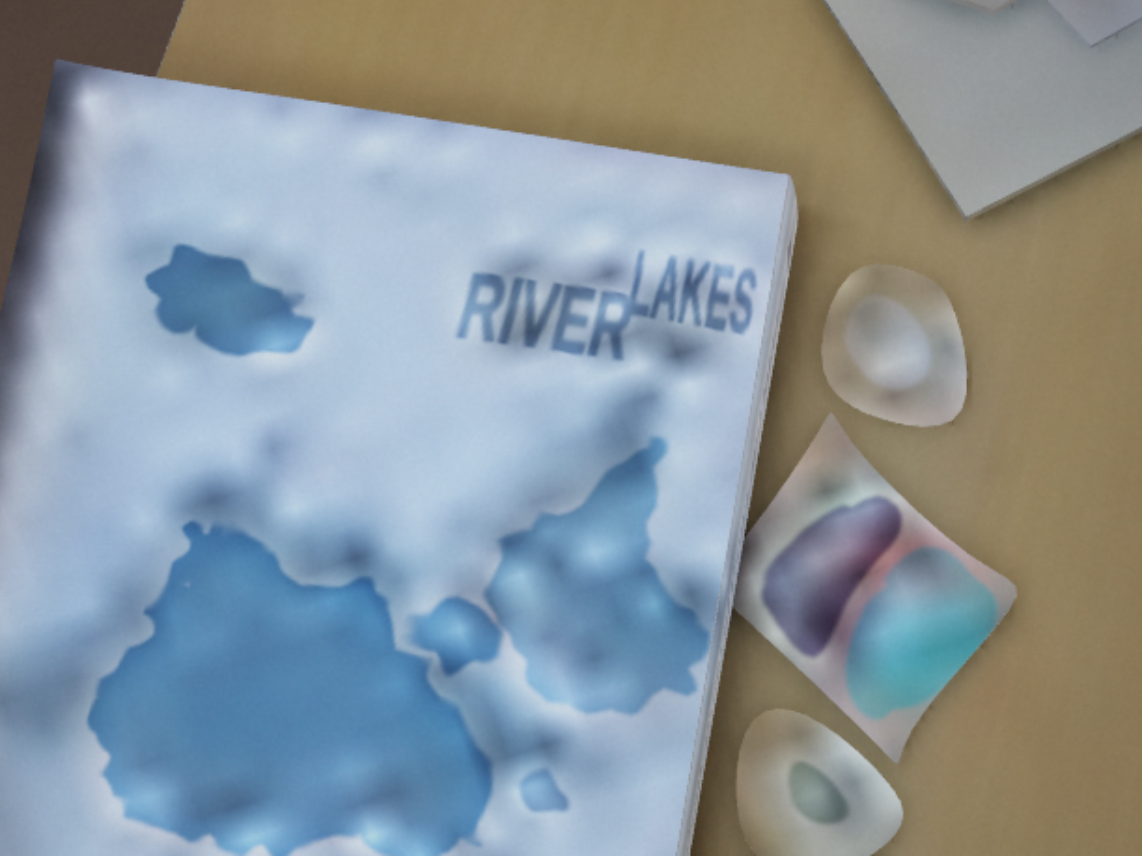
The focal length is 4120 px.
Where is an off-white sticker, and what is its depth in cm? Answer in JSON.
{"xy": [805, 804], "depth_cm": 109.2}
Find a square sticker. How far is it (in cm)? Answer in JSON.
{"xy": [829, 523], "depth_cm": 112.2}
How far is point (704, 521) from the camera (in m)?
1.092
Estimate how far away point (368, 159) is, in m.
1.133
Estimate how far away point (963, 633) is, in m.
1.107
